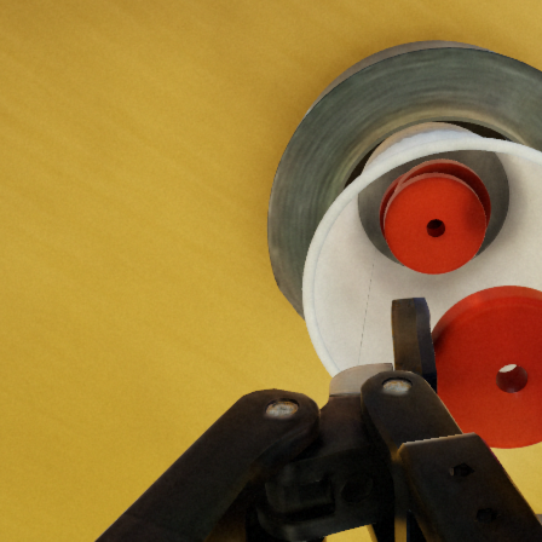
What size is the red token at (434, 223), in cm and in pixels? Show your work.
Actual size ≈ 3.7 cm
Endpoints: (383, 223), (486, 223)
Size in pixels = 486 - 383 = 103 px
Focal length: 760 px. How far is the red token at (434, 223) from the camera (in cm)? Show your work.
Distance = focal length · actual size / size in pixels = 760 · 3.7 / 103 = 27.3 cm
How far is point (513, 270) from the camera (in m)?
0.281
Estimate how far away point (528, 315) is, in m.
0.159
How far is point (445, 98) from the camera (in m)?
0.251
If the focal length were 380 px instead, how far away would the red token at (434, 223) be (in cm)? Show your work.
Distance = focal length · actual size / size in pixels = 380 · 3.7 / 103 = 13.7 cm
